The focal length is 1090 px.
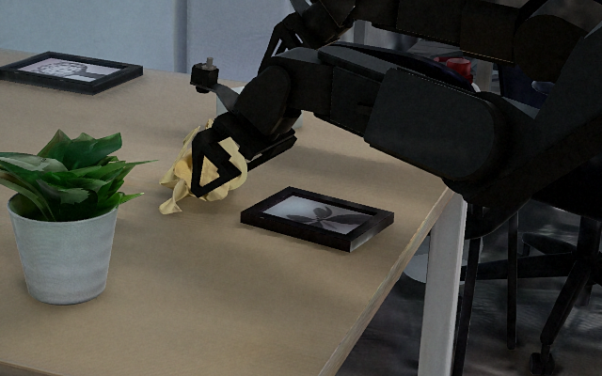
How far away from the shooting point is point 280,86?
123.0cm

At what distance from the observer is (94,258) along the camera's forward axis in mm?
1088

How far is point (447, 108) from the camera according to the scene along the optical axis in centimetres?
102.7

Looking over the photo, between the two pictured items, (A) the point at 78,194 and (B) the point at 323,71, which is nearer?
(A) the point at 78,194

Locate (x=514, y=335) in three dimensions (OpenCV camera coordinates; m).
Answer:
(0.512, 0.352, 2.598)

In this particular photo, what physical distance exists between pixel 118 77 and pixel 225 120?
659mm

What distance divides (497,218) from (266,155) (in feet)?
3.334

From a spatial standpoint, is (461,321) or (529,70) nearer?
(529,70)

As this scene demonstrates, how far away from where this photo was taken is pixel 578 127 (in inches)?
37.15

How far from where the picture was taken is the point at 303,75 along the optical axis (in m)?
1.223

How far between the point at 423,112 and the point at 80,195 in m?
0.343

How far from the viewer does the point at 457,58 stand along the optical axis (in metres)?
2.837

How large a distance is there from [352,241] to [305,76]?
196mm

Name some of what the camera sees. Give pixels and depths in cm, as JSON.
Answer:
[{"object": "green plant", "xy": [73, 185], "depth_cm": 105.0}, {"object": "black chair", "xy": [483, 215], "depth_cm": 221.2}, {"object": "yellow cloth", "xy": [168, 180], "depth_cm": 138.0}]

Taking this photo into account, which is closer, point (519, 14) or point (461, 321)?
point (519, 14)

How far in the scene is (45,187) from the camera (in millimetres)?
1052

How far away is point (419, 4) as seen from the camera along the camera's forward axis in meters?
1.510

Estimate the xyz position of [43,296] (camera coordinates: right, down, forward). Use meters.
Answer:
(-0.260, 0.110, 1.097)
